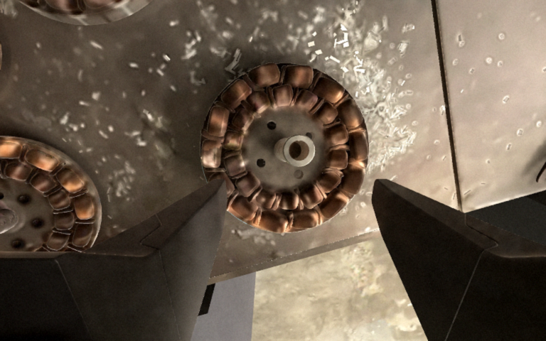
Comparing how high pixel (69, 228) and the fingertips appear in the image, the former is lower.
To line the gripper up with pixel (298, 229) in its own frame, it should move 0.010 m to the right and 0.090 m down.
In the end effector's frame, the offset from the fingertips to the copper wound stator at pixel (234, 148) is 0.041 m to the left, 0.026 m down and 0.111 m forward.
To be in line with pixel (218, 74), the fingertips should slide 0.060 m to the left.
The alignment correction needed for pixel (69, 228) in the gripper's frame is 0.199 m to the left and 0.105 m down.
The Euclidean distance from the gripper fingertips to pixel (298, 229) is 0.130 m.
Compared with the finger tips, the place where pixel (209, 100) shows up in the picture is higher.
